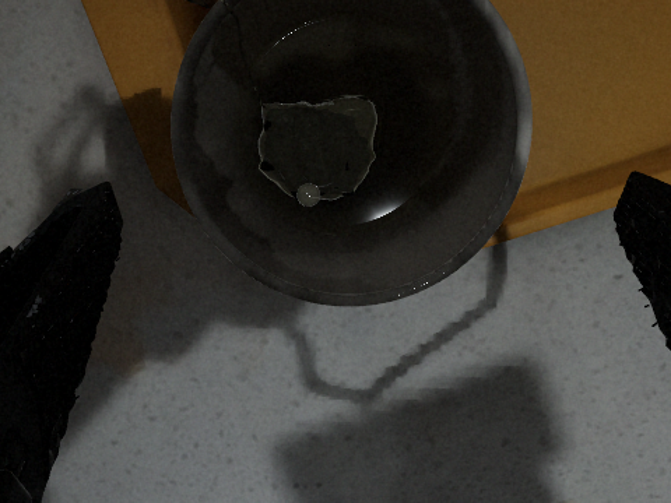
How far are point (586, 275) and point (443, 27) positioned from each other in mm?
145

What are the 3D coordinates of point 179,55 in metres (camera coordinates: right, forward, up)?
(-0.056, 0.206, 0.071)

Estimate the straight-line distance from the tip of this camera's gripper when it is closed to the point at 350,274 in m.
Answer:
0.051

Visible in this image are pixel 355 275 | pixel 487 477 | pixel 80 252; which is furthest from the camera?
pixel 487 477

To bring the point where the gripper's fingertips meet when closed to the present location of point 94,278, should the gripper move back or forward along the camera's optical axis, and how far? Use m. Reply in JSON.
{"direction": "back", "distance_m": 0.019}

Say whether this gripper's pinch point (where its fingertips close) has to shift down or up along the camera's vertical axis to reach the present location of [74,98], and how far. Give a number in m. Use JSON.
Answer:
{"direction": "up", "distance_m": 0.052}

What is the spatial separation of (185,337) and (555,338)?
16.9cm

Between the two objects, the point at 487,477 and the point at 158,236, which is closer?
the point at 158,236

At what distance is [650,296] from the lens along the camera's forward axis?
10.7 centimetres

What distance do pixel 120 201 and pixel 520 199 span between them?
17.0cm

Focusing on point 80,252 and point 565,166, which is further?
point 565,166

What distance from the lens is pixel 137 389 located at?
0.268 meters

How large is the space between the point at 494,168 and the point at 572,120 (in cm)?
10.3

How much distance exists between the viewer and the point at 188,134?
145 mm

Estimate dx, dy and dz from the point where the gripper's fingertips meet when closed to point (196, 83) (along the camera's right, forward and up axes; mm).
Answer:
(-40, 23, 31)

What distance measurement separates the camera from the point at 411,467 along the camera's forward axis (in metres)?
0.281

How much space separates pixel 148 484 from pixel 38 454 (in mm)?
219

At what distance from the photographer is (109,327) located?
0.261 meters

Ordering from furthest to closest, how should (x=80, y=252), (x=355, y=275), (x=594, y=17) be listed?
1. (x=594, y=17)
2. (x=355, y=275)
3. (x=80, y=252)

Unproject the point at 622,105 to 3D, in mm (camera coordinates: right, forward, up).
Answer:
(116, 239, 59)

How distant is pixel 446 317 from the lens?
26.3 centimetres

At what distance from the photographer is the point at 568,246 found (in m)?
0.256

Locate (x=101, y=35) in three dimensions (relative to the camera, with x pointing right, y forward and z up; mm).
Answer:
(-84, 204, 77)

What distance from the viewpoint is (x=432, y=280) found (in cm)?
15.2

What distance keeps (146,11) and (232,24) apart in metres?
0.074

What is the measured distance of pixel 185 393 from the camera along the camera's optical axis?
26.9 centimetres
